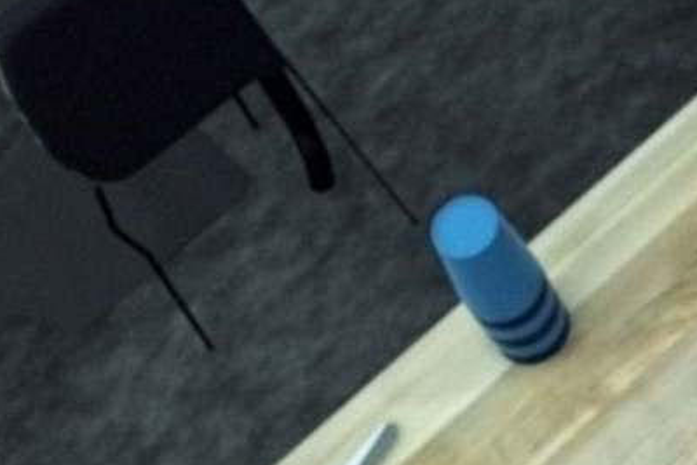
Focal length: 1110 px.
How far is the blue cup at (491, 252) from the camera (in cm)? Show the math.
Actual span ≈ 6.5 cm
Edges: (455, 284), (515, 233)
Span in pixels = √((515 − 455)² + (284 − 233)²) = 79 px
Depth = focal length × actual span ÷ span in pixels = 1110 × 6.5 ÷ 79 = 91.3 cm
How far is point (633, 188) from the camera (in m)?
1.08
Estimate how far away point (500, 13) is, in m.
2.42
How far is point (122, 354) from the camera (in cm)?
222.4
